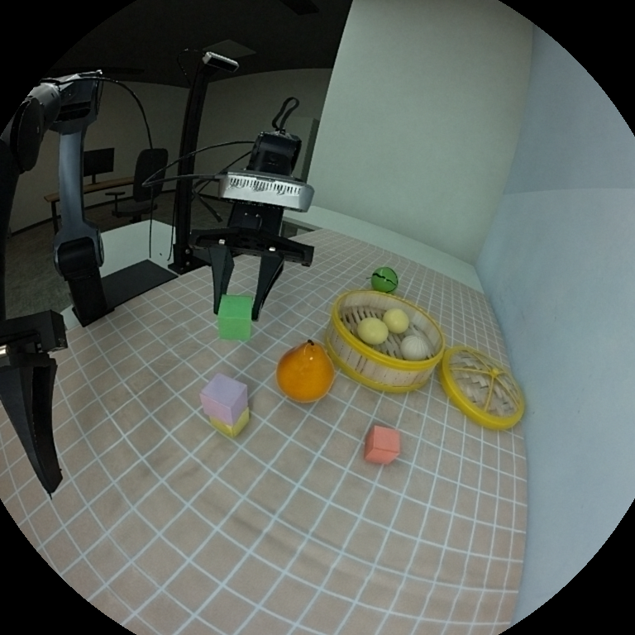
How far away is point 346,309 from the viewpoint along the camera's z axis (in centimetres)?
51.4

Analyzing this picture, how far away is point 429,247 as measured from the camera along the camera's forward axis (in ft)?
4.728

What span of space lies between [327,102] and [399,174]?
0.754 metres

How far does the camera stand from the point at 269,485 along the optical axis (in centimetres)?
22.7

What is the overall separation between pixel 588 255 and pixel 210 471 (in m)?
0.727

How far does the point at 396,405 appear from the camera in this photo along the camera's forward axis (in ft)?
1.179

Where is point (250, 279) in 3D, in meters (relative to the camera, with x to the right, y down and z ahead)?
(-0.163, -0.093, 0.591)

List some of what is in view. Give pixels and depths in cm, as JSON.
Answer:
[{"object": "purple cube", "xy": [231, 400], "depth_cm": 23.1}, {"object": "green watermelon", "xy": [384, 274], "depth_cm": 62.4}, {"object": "steamer lid", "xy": [494, 396], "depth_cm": 36.8}, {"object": "green cube", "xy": [241, 306], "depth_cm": 24.4}, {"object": "orange fruit", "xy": [314, 369], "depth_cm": 29.3}, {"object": "white bun", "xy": [415, 350], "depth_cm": 39.5}]

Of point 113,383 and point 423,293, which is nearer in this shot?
point 113,383

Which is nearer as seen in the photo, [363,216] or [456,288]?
[456,288]

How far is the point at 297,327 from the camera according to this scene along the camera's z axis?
472 mm

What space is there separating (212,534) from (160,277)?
532 millimetres

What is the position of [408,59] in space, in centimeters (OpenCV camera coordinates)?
(58.6, -166.8, 93.6)

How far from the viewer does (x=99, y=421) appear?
8.51 inches

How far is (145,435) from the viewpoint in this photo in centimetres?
23.0

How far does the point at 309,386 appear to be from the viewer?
299 mm

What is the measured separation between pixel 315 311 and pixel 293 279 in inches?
5.60

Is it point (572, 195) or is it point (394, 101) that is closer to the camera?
point (572, 195)
